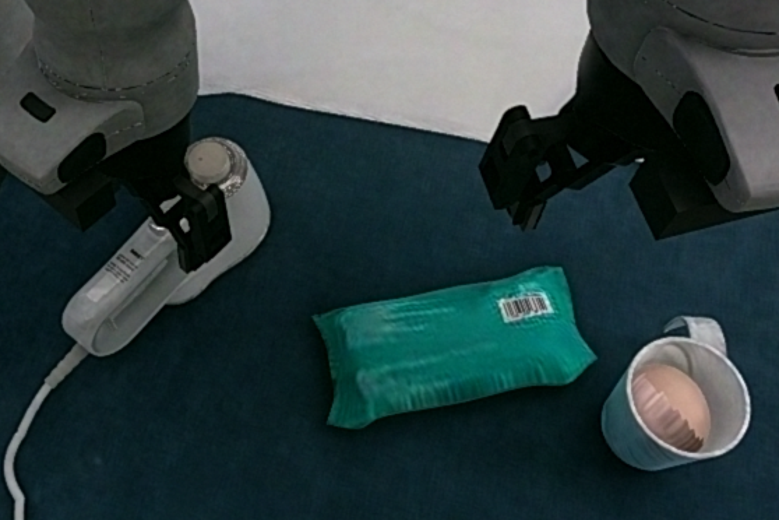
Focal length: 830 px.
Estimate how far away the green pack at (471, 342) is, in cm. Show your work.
Actual size ≈ 19.3 cm
Endpoints: (331, 372), (574, 321)
Apparent size = sqrt((574 - 331)^2 + (372 - 321)^2) = 248 px
Distance = focal length * actual size / apparent size = 830 * 19.3 / 248 = 64.6 cm
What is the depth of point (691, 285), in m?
0.678
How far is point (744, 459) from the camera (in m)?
0.612
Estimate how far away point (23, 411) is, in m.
0.646
